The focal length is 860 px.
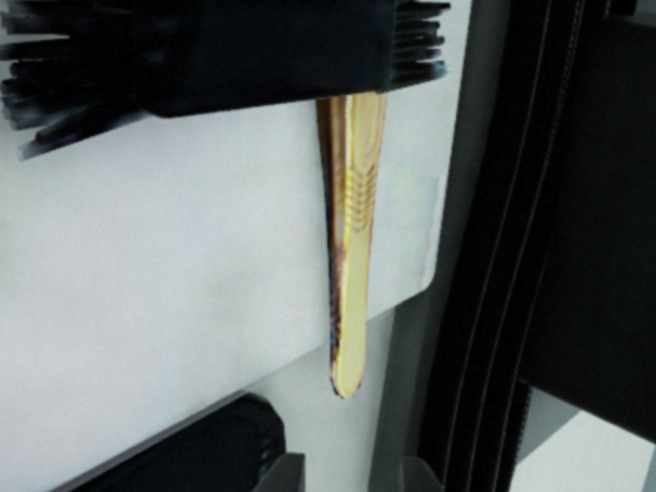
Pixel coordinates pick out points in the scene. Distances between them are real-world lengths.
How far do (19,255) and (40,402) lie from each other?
0.65 inches

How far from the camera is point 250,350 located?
0.361 feet

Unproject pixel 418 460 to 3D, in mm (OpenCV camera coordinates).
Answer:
(12, 27, 109)

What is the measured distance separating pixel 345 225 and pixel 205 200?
21 millimetres

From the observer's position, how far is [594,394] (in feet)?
0.51

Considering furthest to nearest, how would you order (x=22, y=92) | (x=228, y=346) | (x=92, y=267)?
(x=228, y=346) > (x=92, y=267) > (x=22, y=92)

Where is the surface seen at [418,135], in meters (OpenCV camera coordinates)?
(0.013, -0.016, 0.123)

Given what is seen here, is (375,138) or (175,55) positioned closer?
(175,55)

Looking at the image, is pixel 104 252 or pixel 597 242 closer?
pixel 104 252

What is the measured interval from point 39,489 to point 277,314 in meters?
0.04

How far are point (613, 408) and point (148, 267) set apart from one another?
9.6 cm

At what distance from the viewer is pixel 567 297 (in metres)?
0.15

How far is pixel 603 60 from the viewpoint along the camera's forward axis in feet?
0.46

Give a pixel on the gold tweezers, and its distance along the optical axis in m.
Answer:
(362, 129), 0.101 m

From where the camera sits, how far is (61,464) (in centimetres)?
9.2

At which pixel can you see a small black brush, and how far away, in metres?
[308, 15], 0.079 metres

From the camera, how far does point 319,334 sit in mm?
121

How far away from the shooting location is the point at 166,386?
10.0 centimetres

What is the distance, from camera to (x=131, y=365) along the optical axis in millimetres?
95
